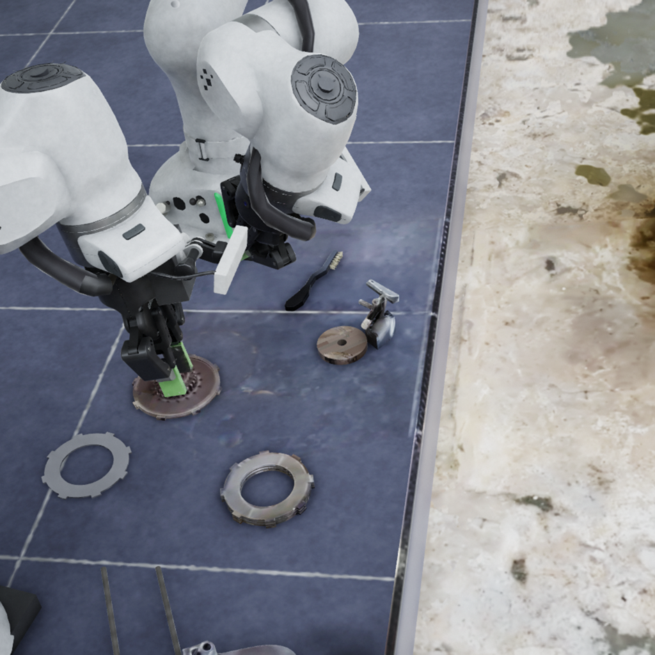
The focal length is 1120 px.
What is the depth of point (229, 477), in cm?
126.4
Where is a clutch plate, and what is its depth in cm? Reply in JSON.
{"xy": [254, 462], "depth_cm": 127.7}
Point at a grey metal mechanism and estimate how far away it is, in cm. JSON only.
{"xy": [373, 331], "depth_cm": 140.8}
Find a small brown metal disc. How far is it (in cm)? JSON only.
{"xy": [355, 335], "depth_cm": 142.8}
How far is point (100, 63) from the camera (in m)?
2.101
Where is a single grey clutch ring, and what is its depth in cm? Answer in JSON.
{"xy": [68, 489], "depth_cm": 128.9}
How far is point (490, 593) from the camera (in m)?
1.334
